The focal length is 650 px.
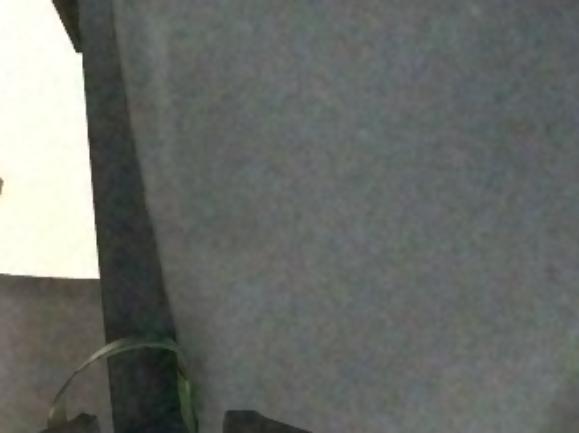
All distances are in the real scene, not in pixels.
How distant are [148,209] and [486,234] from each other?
0.351 ft

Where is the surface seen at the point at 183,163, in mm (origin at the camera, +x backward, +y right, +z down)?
(-180, -30, -15)

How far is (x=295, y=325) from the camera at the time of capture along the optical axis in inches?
7.48

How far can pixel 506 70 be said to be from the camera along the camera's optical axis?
0.20 metres

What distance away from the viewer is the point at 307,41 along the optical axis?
7.40 inches

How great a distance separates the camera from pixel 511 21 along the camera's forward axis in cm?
20.4

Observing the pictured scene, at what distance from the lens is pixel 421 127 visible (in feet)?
0.65

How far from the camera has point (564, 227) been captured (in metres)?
0.21

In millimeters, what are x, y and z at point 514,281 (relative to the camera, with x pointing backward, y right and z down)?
(-206, 76, 21)

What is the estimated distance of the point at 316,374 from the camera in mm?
192

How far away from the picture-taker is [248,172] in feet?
0.61

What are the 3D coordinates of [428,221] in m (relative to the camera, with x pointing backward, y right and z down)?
(-0.198, 0.044, 0.002)

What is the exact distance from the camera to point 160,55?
17.8 centimetres

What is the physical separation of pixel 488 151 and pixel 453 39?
3.7 centimetres
